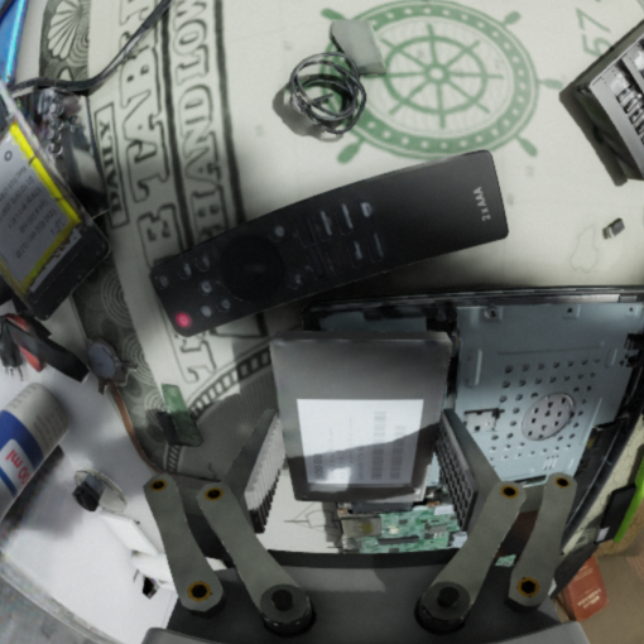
The distance between the lens and the hard drive seen at <374, 394> is 0.136m.
The true width of the hard drive seen at <374, 394> is 0.070m.
From the image, the width of the black remote control is estimated at 0.042m.
